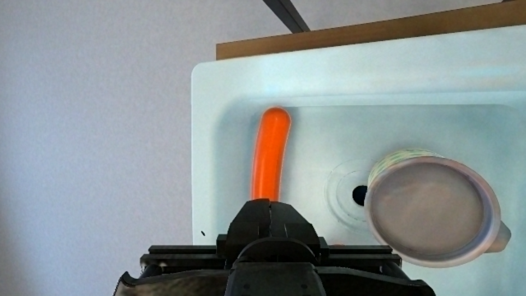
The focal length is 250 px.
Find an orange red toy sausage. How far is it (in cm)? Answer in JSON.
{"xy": [274, 156], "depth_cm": 20.7}
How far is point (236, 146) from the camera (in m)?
0.219
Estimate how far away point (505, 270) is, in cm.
17.5
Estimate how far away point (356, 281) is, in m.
0.077
